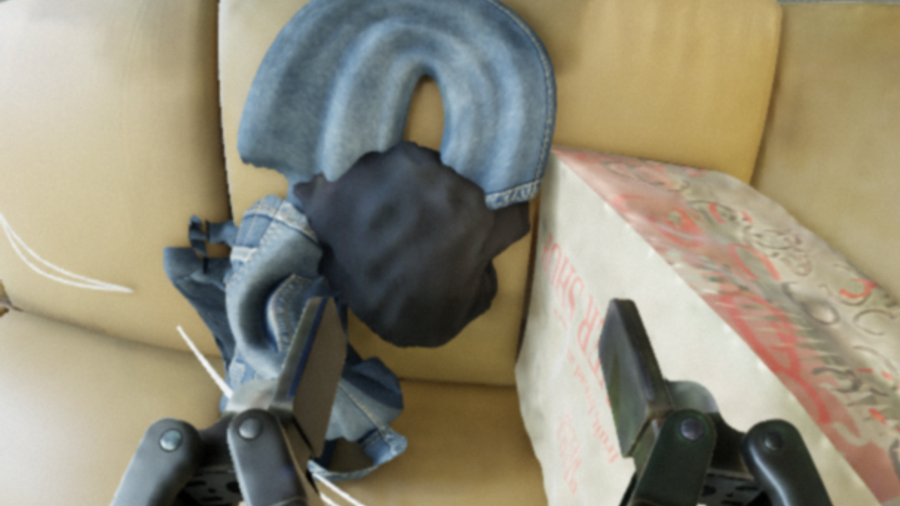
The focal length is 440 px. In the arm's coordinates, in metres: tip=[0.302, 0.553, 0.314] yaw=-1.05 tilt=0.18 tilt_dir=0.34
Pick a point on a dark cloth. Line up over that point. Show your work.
Dark cloth: pixel (377, 248)
Going straight down, the gripper lands at: (463, 146)
Error right in the picture ≈ -0.067 m
Error up in the picture ≈ -0.073 m
Picture right, in the arm's axes = (cos(yaw), sin(yaw)) = (cos(-1.05), sin(-1.05)) = (0.498, -0.867)
Picture up, in the arm's axes = (-sin(yaw), cos(yaw)) = (0.867, 0.498)
Move = error right · picture right + error up · picture up = -0.067 · (0.498, -0.867) + (-0.073) · (0.867, 0.498) = (-0.097, 0.022) m
New position = tip + move = (0.302, 0.553) + (-0.097, 0.022) = (0.205, 0.575) m
Distance to move = √((-0.097)² + 0.022²) = 0.099 m
Lined up to begin with (within 0.02 m)? 0.099 ≥ 0.02, so no
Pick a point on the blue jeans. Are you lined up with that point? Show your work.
Blue jeans: pixel (299, 123)
Going straight down, the gripper lands at: (463, 146)
Error right in the picture ≈ -0.134 m
Error up in the picture ≈ 0.022 m
Picture right, in the arm's axes = (cos(yaw), sin(yaw)) = (cos(-1.05), sin(-1.05)) = (0.498, -0.867)
Picture up, in the arm's axes = (-sin(yaw), cos(yaw)) = (0.867, 0.498)
Move = error right · picture right + error up · picture up = -0.134 · (0.498, -0.867) + 0.022 · (0.867, 0.498) = (-0.048, 0.127) m
New position = tip + move = (0.302, 0.553) + (-0.048, 0.127) = (0.254, 0.680) m
Distance to move = √((-0.048)² + 0.127²) = 0.136 m
Lined up (within 0.02 m)? 0.136 ≥ 0.02, so no
